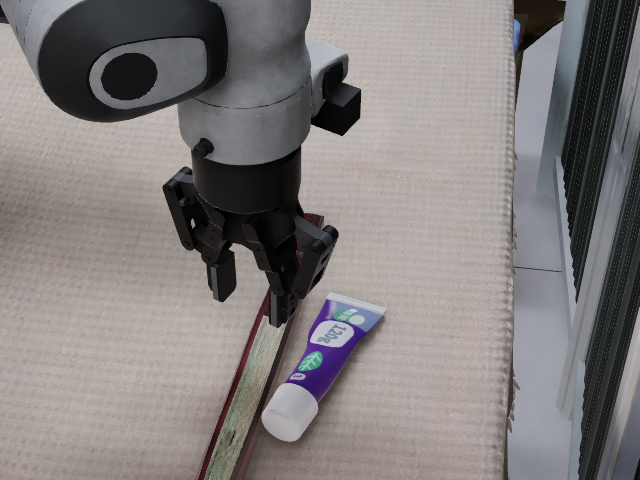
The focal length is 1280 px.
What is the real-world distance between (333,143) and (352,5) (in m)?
0.256

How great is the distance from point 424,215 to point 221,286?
0.274 meters

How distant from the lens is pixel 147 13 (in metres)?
0.713

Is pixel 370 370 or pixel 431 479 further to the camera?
pixel 370 370

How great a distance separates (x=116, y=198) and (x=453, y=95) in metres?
0.367

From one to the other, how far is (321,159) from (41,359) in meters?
0.348

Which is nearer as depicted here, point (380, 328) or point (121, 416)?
point (121, 416)

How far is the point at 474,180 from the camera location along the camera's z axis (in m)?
1.207

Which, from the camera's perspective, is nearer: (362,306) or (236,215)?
(236,215)

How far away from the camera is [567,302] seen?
1993 mm

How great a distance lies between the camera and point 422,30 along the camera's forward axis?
55.15 inches

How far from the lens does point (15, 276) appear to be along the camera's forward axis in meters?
1.103

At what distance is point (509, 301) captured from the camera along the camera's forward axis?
108.7 cm

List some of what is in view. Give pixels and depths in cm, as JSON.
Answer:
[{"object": "purple toothpaste tube", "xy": [324, 368], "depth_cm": 98.9}]

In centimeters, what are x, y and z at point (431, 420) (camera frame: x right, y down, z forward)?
(8.6, 14.0, 98.7)

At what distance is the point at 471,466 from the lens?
3.130 feet

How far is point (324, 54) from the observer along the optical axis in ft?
2.844

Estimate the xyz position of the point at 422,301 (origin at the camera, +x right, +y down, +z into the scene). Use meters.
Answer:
(0.087, 0.052, 1.085)
